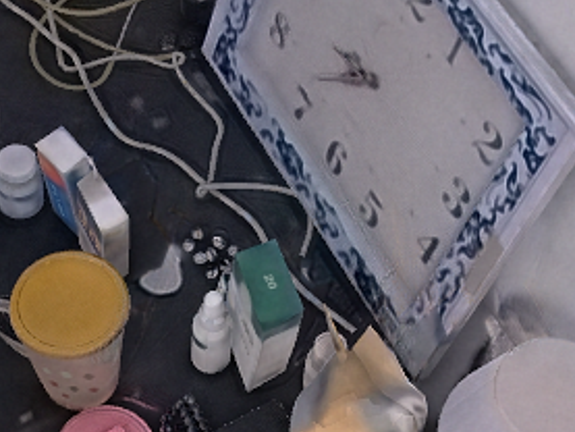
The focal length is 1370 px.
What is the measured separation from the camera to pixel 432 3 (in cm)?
98.4

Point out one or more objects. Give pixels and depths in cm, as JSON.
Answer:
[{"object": "wall clock", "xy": [368, 142], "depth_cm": 109.9}]

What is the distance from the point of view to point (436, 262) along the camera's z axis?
1.057 m

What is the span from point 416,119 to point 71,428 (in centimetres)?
34.8

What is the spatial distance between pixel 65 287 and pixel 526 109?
349 millimetres

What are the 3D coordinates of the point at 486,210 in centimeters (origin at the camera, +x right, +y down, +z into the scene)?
(14.3, -0.4, 97.6)

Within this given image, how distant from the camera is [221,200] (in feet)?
3.872

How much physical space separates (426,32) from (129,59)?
35.4cm

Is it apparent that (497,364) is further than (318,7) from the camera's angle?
No

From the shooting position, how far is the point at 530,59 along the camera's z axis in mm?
895

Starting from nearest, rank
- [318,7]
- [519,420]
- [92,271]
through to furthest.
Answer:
[519,420]
[92,271]
[318,7]

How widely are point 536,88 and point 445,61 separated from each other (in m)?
0.112

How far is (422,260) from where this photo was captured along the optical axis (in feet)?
3.518

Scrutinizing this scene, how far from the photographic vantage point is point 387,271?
1106mm

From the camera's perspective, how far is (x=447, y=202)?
1.028 m

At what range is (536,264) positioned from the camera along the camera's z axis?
1037 millimetres

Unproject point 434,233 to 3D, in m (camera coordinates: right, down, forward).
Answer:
(0.113, 0.014, 1.050)
